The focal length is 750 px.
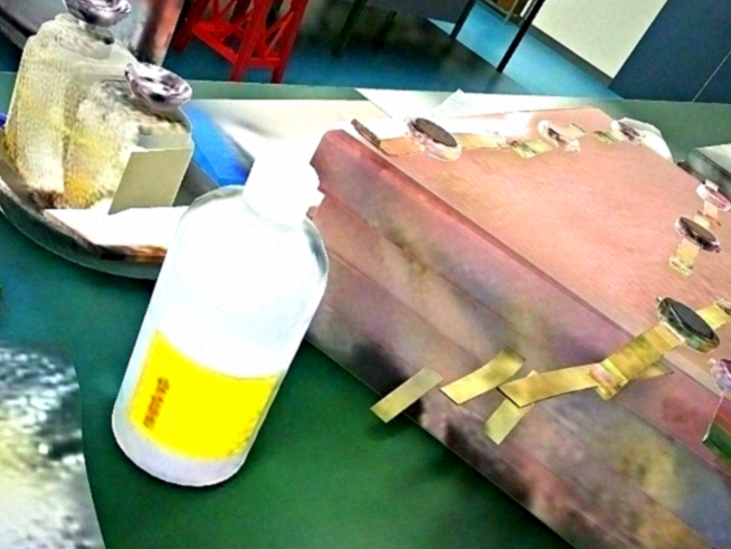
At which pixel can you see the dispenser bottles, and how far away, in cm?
(124,126), 42.8 cm

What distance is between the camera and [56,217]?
43.5 centimetres

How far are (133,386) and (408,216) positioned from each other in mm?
173

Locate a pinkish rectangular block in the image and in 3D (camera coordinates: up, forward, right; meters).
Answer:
[455, 436], at (-0.102, 0.465, 0.056)

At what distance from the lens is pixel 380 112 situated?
0.96 meters

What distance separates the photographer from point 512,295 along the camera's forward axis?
0.41 meters

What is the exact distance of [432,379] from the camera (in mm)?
451

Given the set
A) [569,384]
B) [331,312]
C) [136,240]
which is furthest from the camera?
[331,312]

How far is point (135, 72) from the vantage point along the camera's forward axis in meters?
0.46

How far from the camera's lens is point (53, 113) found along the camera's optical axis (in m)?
0.45

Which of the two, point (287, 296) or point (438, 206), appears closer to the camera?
point (287, 296)

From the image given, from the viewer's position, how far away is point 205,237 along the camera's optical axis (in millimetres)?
303

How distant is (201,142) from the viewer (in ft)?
2.06

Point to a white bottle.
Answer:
[234, 313]

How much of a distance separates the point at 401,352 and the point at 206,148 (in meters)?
0.27

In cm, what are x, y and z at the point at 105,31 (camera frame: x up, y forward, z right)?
(14.5, 46.2, -15.6)

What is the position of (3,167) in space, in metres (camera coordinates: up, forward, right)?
(0.068, 0.488, -0.232)

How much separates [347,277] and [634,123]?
3.983 ft

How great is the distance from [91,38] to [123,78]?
3.0 centimetres

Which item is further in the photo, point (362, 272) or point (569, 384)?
point (362, 272)
